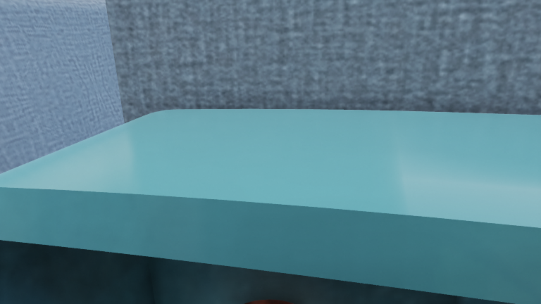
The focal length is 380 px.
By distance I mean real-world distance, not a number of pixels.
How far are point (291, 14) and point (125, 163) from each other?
9.5cm

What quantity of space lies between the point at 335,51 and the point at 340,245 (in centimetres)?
10.5

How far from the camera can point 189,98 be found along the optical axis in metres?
0.175

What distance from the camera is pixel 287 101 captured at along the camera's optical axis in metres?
0.165

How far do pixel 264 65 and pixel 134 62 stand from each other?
2.42 inches

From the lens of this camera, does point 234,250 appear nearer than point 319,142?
Yes

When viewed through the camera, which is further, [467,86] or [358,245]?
[467,86]

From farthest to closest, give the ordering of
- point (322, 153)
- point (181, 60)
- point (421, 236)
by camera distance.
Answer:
point (181, 60)
point (322, 153)
point (421, 236)

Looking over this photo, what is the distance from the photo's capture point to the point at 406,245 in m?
0.063

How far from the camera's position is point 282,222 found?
0.067m

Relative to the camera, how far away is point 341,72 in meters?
0.155

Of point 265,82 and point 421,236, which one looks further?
point 265,82

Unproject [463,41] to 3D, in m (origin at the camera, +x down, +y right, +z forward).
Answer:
(-0.041, 0.071, 0.141)

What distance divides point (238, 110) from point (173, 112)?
0.026 meters

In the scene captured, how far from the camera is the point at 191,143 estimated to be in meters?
0.104

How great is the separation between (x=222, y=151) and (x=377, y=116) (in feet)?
0.188

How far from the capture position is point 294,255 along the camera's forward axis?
0.224ft

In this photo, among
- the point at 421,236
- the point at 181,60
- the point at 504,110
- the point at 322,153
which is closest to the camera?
the point at 421,236

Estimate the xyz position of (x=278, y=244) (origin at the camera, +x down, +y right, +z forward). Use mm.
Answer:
(16, 1, 68)

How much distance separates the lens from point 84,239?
79 mm

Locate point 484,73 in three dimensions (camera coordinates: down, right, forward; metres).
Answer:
(-0.029, 0.080, 0.143)

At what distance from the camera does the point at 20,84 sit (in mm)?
246

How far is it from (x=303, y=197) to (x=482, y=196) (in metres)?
0.031
